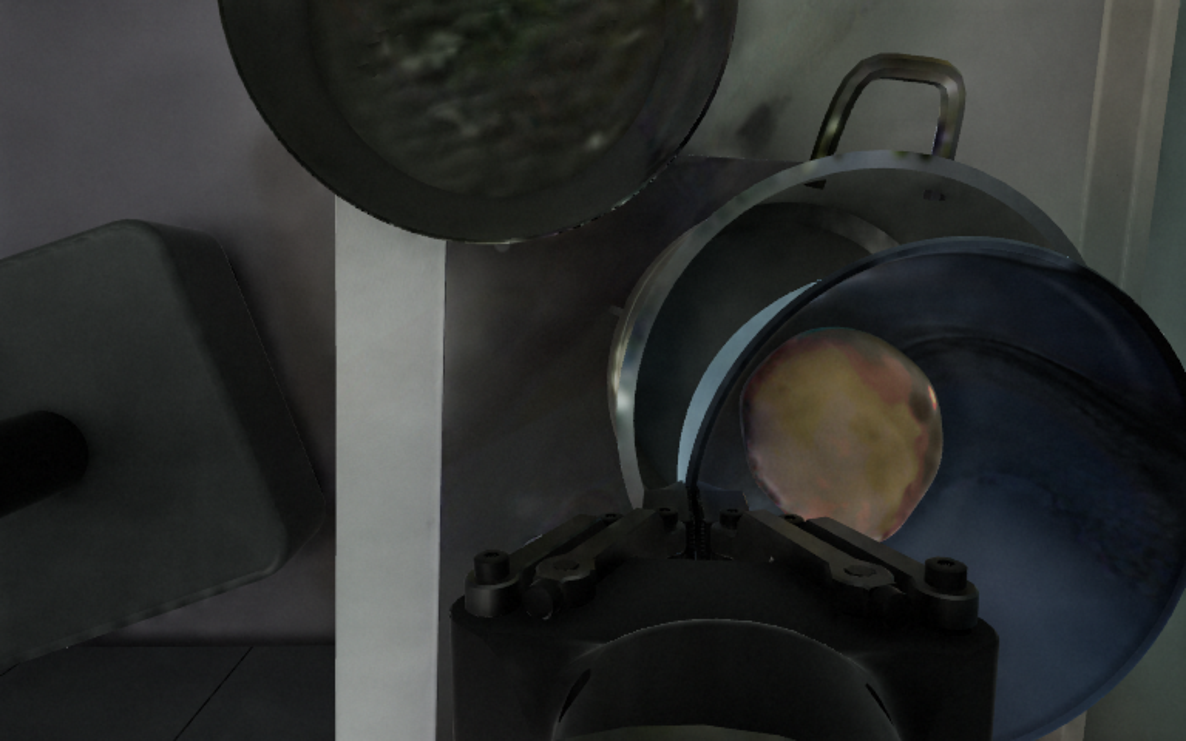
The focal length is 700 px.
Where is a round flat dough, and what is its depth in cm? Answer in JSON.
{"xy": [803, 433], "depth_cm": 27.4}
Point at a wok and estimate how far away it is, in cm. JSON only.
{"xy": [295, 102], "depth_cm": 46.1}
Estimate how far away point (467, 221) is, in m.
0.47
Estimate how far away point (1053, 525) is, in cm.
27.0
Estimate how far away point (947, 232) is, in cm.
39.9
